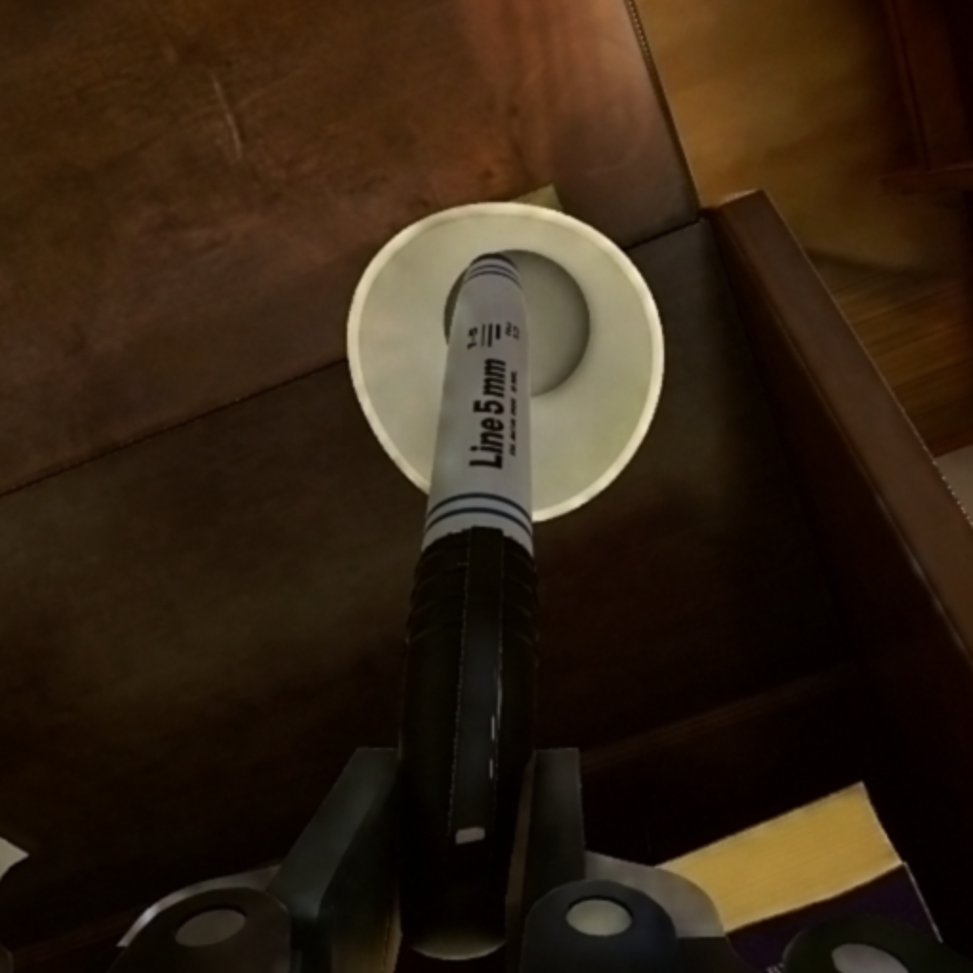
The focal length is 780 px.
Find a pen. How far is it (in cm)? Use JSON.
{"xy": [472, 449], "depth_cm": 13.2}
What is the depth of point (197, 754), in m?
0.379
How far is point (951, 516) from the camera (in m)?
0.227
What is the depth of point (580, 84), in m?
0.309
